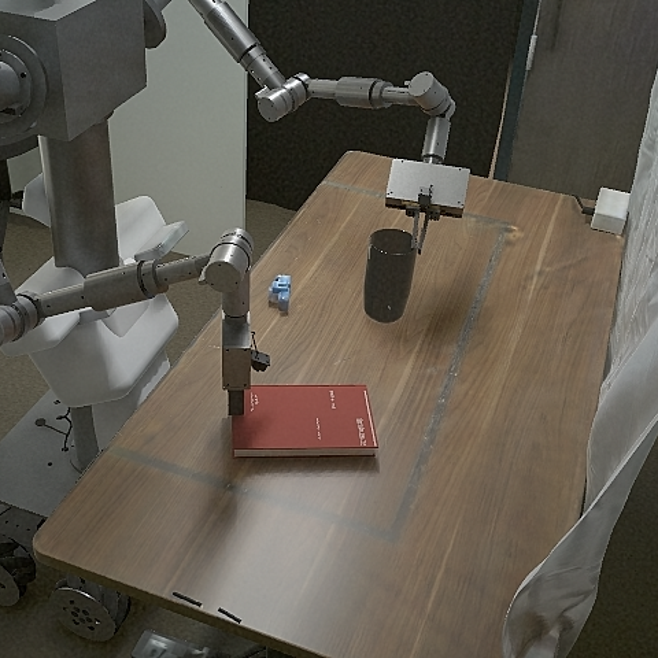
(1) How much distance lies between the white power socket box at 610,222 and the red book at 343,420, point to point?
Options: 0.98 m | 2.09 m
Solution: 0.98 m
(2) Give me the width of the dark grey container, please.
Options: 0.04 m | 0.20 m | 0.42 m | 0.09 m
Solution: 0.09 m
(3) Work out how long the dark grey container is.
Options: 0.18 m | 0.34 m
Solution: 0.18 m
(4) So how long's the red book?
Options: 0.12 m | 0.23 m | 0.06 m
Solution: 0.23 m
(5) How far is the red book from where the picture was taken?
Options: 0.89 m | 1.50 m | 2.53 m
Solution: 1.50 m
